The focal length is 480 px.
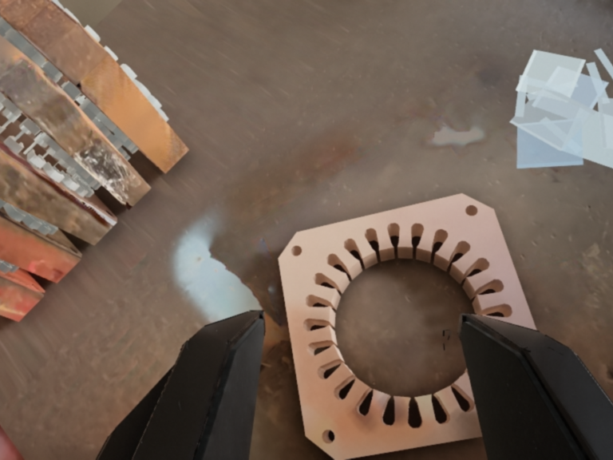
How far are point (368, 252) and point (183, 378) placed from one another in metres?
0.222

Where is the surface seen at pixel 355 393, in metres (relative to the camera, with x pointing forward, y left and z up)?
(0.257, -0.026, -0.087)

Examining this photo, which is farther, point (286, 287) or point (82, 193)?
point (82, 193)

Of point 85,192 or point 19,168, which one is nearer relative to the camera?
point 19,168

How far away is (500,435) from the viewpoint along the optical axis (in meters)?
0.080

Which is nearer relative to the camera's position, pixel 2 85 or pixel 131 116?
pixel 2 85

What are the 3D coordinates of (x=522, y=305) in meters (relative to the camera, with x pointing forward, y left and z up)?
(0.256, -0.114, -0.040)

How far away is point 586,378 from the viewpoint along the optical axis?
67 mm

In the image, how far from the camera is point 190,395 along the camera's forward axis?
0.064 meters

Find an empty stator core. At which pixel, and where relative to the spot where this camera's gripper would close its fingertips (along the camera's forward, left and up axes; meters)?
(326, 410), offset (0.151, 0.001, -0.076)

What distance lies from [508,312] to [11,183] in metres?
0.277

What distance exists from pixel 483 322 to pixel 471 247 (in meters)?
0.189

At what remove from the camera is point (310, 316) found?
0.276 meters

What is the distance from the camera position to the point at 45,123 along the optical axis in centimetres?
24.9

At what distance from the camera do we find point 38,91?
244mm

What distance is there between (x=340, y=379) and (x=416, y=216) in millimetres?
103

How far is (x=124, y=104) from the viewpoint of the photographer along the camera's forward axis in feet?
0.915

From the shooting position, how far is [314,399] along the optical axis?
260mm
